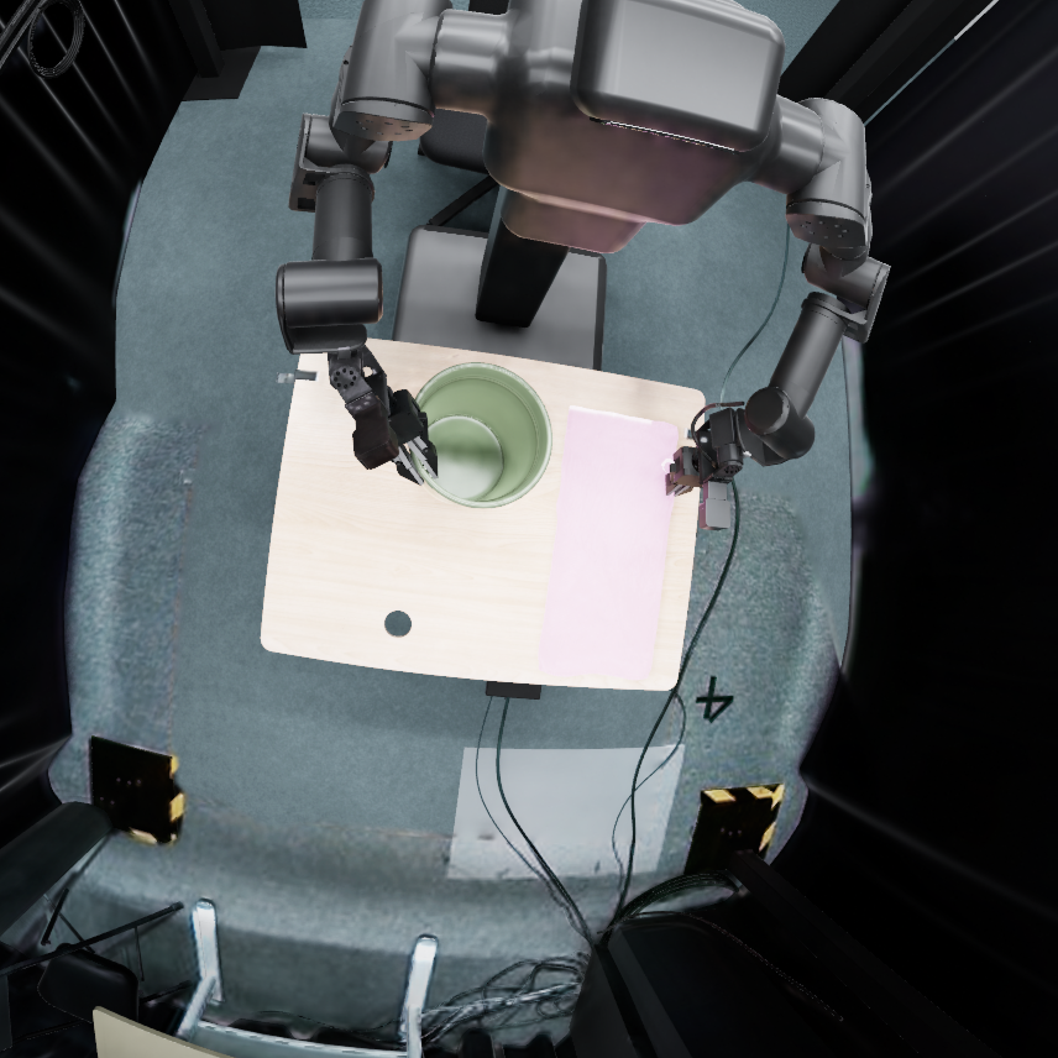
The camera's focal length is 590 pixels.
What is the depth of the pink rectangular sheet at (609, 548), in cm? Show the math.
Actual span ≈ 49.2 cm
Opposite edges: (594, 673), (625, 415)
Span in pixels = √((625 - 594)² + (673 - 415)²) = 260 px
Depth = focal length × actual span / span in pixels = 590 × 49.2 / 260 = 111.6 cm
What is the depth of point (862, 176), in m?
0.438
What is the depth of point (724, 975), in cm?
120.3
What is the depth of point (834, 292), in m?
0.717
